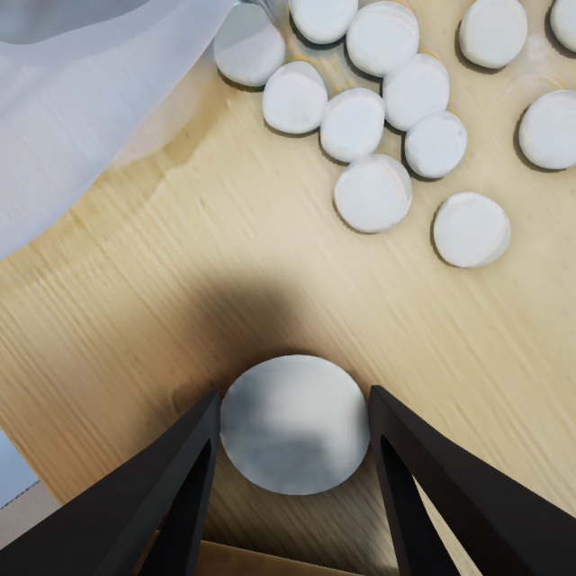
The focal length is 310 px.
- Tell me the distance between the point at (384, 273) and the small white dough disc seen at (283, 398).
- about 0.063 m
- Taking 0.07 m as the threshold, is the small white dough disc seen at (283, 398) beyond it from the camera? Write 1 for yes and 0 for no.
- 1
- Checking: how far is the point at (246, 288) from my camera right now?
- about 0.128 m
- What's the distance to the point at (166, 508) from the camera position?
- about 0.063 m
